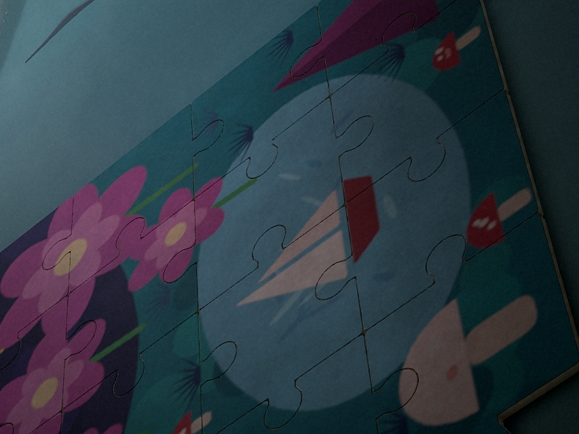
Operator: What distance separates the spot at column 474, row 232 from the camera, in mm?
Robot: About 373 mm.
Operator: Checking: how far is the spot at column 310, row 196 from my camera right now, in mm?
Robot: About 427 mm.
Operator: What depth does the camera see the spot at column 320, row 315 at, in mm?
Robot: About 394 mm.
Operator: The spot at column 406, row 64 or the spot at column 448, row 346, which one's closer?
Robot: The spot at column 448, row 346.
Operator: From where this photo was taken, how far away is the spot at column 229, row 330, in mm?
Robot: About 416 mm.
